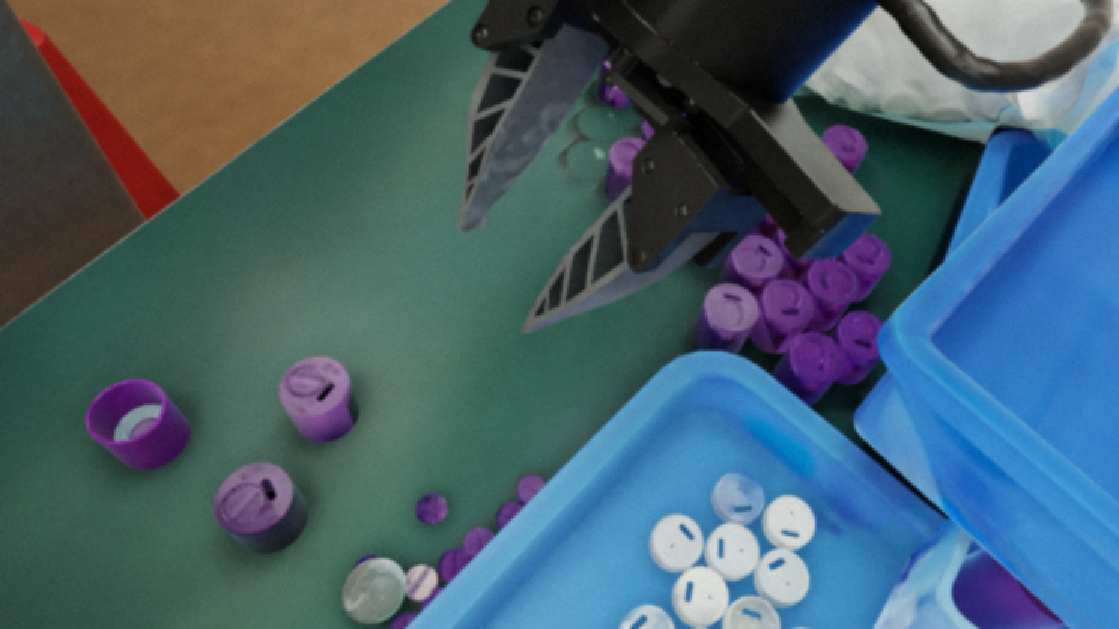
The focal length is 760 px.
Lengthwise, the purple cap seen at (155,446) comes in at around 3.9 cm.
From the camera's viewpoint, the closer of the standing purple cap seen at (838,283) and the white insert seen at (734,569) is the white insert.
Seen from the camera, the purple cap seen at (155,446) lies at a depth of 30.3 cm.
